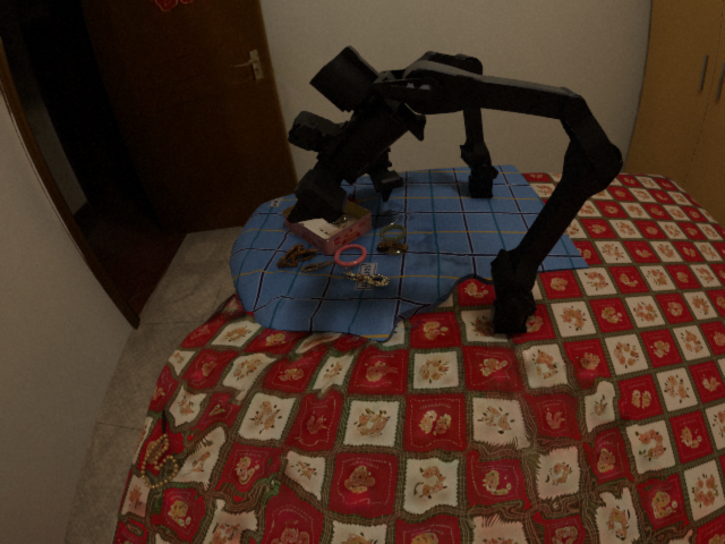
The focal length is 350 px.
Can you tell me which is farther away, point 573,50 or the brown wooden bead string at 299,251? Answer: Point 573,50.
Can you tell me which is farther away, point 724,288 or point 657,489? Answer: Point 724,288.
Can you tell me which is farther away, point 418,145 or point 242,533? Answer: Point 418,145.
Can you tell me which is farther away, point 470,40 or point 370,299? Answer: Point 470,40.
